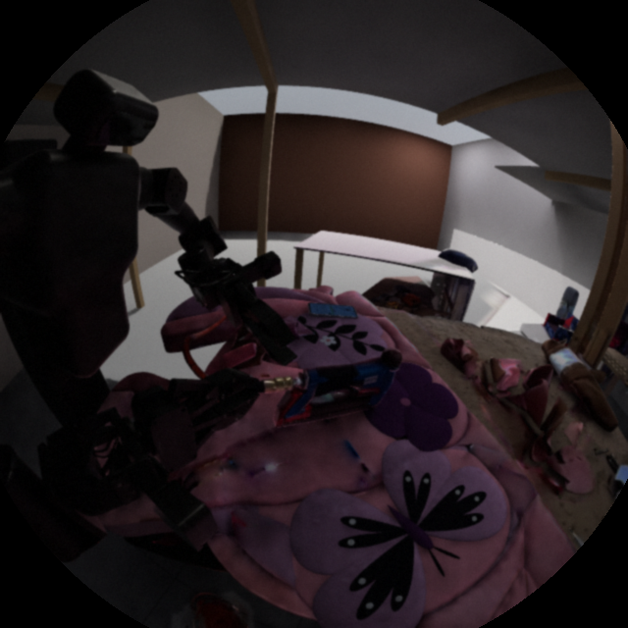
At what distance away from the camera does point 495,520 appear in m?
0.22

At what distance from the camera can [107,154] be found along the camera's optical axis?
0.21 meters

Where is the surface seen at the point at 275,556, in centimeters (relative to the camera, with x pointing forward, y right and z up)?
(20.3, -5.1, -31.7)

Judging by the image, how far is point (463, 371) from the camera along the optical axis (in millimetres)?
713

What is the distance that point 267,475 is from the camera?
30.8 centimetres

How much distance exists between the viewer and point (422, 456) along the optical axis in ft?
1.19

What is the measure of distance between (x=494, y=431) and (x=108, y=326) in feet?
3.02

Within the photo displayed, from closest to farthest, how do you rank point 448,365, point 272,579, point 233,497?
point 272,579 → point 233,497 → point 448,365

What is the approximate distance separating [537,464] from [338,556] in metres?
0.58

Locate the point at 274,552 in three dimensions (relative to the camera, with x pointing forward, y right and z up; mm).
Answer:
(207, -52, -312)

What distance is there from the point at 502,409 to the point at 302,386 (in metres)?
0.66

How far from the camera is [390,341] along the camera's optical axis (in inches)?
27.40

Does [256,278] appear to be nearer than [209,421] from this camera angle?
No

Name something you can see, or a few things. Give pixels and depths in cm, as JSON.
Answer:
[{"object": "blue pneumatic stapler", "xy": [297, 409], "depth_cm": 36.8}, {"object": "smartphone", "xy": [332, 313], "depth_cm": 79.0}]

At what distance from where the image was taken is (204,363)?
2047 millimetres

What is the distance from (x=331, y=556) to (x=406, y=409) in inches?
12.74

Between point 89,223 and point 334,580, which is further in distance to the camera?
point 89,223

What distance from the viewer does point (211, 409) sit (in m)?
0.28
